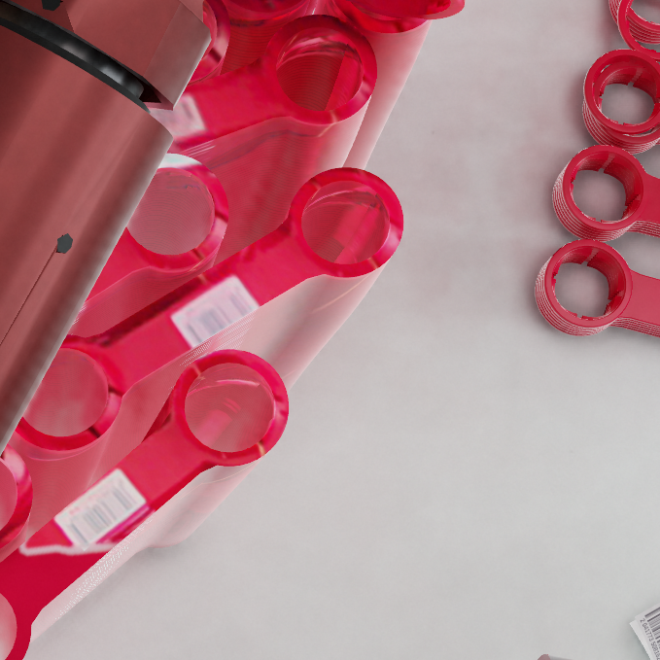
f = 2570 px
Question: depth from camera for the surface at (620, 313)
Answer in cm. A rough figure will do.
Answer: 113 cm.

Question: distance camera the surface at (90, 545)
Answer in cm. A rough figure will do.
Answer: 84 cm.

Question: How far off is the surface at (620, 313) from the surface at (651, 290)? Answer in cm. A rough figure will do.
Answer: 2 cm.

